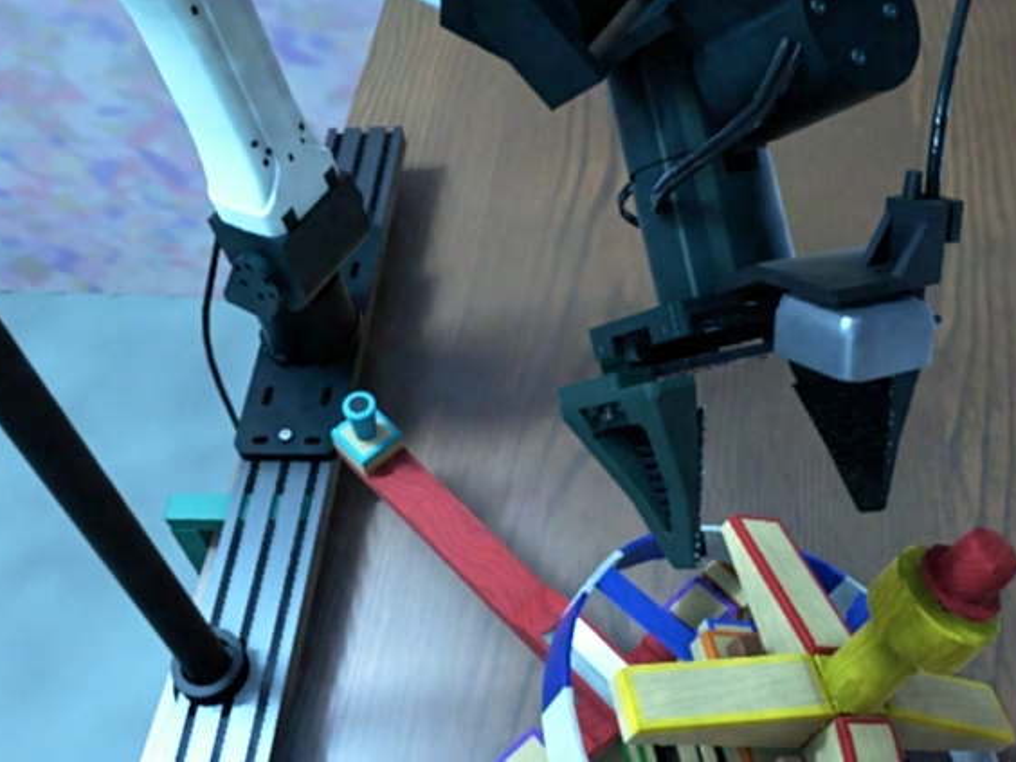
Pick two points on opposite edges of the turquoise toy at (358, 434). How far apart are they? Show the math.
Actual size: about 3.4 cm
Edges: (340, 450), (383, 415)
Apparent size = sqrt((383 - 340)^2 + (450 - 415)^2) = 55 px
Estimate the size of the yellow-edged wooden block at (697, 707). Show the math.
Actual size: about 10.0 cm
Edges: (616, 713), (828, 698)
Apparent size = sqrt((828 - 616)^2 + (713 - 698)^2) = 213 px
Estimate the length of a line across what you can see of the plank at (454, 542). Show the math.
Actual size: about 3.1 cm
Edges: (439, 558), (477, 520)
Apparent size = sqrt((477 - 439)^2 + (558 - 520)^2) = 54 px
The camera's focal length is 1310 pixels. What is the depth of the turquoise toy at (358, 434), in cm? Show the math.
Distance = focal length * actual size / apparent size = 1310 * 3.4 / 55 = 81.0 cm
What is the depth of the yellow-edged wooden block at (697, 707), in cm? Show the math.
Distance = focal length * actual size / apparent size = 1310 * 10.0 / 213 = 61.5 cm
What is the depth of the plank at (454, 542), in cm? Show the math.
Distance = focal length * actual size / apparent size = 1310 * 3.1 / 54 = 75.2 cm
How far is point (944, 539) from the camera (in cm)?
79.9
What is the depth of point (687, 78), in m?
0.50
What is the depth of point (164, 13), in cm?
65.7
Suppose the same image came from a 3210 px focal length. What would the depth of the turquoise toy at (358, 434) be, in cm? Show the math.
Distance = focal length * actual size / apparent size = 3210 * 3.4 / 55 = 198.4 cm
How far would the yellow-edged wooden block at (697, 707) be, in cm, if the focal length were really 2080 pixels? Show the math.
Distance = focal length * actual size / apparent size = 2080 * 10.0 / 213 = 97.7 cm
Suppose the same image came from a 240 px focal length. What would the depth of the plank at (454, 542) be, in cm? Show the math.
Distance = focal length * actual size / apparent size = 240 * 3.1 / 54 = 13.8 cm
